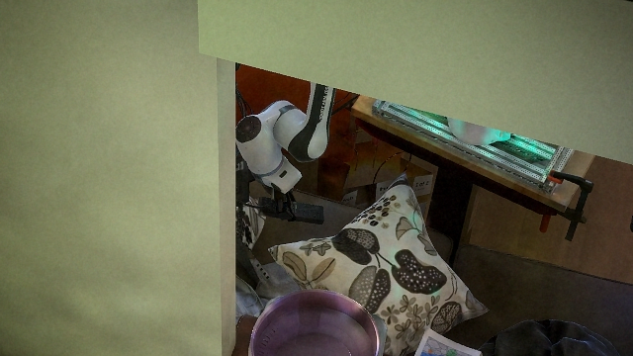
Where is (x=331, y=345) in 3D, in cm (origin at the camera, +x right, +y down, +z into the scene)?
(3.0, 33.1, 281.7)

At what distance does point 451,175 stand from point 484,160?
14.8 centimetres

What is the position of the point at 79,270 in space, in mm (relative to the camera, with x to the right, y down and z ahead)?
(-451, 176, 2715)

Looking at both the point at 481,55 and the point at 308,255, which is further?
the point at 308,255

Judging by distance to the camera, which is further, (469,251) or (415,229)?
(469,251)

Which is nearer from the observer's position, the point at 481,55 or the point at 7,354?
the point at 481,55

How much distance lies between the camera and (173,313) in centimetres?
274.3

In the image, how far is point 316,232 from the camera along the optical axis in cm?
387.2

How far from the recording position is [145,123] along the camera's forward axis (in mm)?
2268

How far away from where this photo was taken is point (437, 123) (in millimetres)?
3628

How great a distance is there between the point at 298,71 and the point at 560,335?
1825mm

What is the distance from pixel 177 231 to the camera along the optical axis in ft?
8.205

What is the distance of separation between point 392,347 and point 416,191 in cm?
73.5

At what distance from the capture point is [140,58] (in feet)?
7.019

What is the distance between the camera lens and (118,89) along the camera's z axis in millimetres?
2218

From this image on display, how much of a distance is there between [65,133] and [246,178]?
45.74 inches

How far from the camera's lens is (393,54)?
189.8cm

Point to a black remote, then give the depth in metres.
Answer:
[317, 218], 3.614 metres
